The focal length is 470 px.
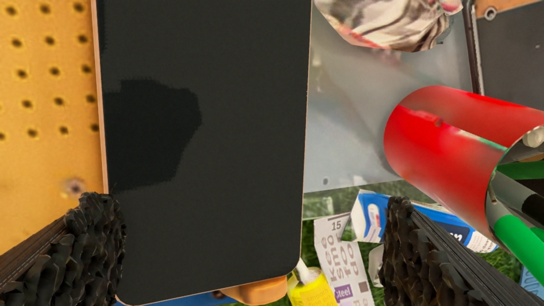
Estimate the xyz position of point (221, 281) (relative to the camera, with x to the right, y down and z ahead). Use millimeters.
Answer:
(-19, 49, 180)

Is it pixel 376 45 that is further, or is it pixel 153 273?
pixel 376 45

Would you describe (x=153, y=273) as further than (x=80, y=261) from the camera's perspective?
Yes

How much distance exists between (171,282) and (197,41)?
0.086 m

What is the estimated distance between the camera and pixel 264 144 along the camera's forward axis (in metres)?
0.173

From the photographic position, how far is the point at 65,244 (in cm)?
7.4

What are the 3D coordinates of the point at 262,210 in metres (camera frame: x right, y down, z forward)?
(-0.004, 0.022, 0.179)

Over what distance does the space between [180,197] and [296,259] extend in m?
0.057

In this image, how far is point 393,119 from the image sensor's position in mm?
297

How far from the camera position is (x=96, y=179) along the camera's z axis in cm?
17.1

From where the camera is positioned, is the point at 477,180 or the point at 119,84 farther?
the point at 477,180

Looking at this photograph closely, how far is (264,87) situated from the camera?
167mm

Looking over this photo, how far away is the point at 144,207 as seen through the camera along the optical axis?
16.0cm

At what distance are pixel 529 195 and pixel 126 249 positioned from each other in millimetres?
183

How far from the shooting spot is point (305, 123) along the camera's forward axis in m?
0.178

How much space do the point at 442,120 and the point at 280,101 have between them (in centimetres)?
12.0

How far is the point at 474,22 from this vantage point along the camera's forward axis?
0.295 meters
